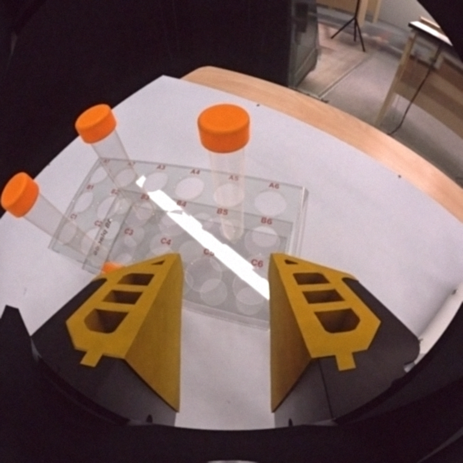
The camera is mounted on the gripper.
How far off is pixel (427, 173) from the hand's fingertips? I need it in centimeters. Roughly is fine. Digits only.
33
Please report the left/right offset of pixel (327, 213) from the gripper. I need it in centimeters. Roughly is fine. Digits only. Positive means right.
9
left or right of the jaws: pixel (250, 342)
right
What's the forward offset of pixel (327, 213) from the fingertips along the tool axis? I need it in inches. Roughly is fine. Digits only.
4
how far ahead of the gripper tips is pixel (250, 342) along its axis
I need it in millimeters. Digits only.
7
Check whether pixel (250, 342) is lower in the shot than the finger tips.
yes
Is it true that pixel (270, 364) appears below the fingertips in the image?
yes
